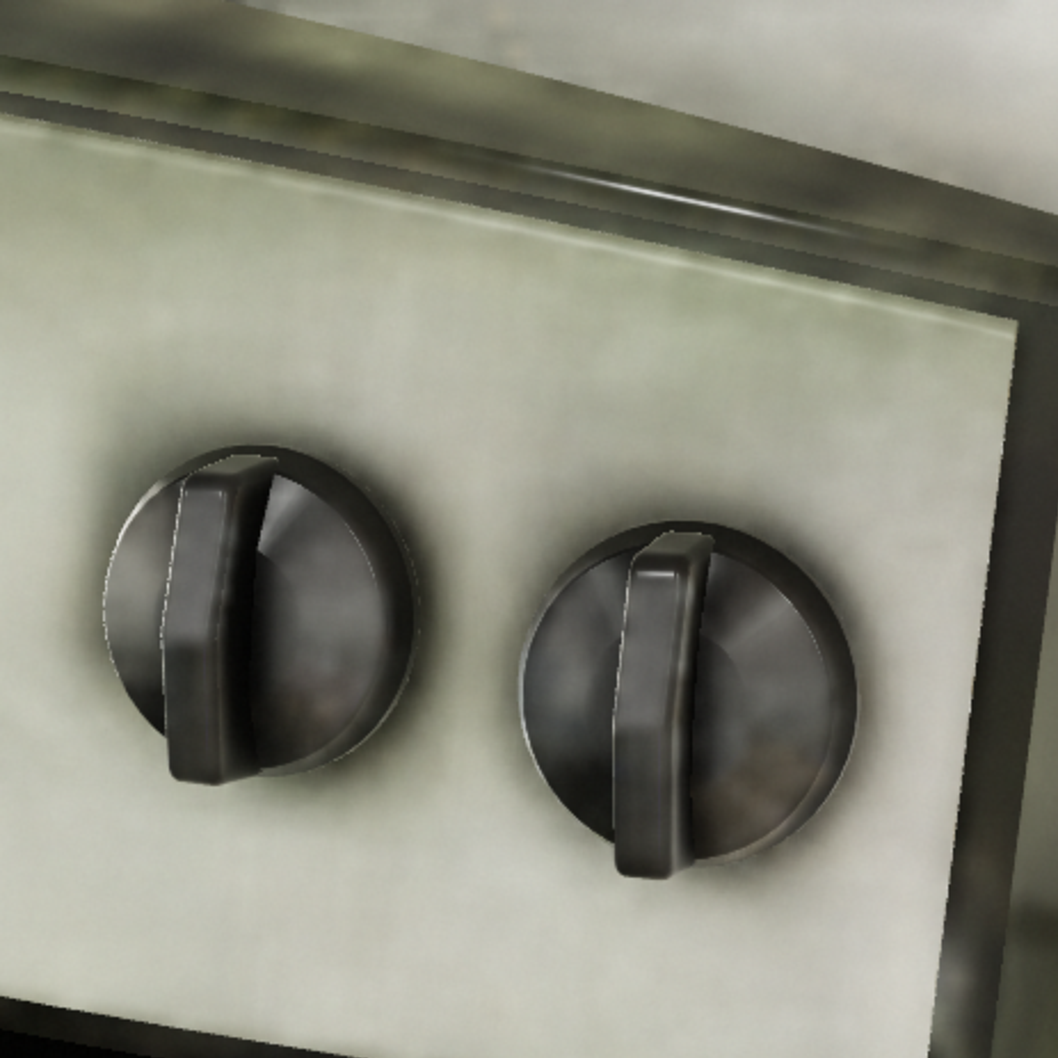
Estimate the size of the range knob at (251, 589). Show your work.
Real size: about 5.3 cm
Edge pixels: (187, 461), (335, 758)
Apparent size = sqrt((335 - 187)^2 + (758 - 461)^2) = 332 px
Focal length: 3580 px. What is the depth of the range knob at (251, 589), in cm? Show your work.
Depth = focal length * real size / apparent size = 3580 * 5.3 / 332 = 57.2 cm
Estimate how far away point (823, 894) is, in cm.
55.4
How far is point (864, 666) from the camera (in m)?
0.549
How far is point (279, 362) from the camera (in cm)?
57.3
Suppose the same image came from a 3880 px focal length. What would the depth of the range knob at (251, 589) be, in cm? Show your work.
Depth = focal length * real size / apparent size = 3880 * 5.3 / 332 = 61.9 cm
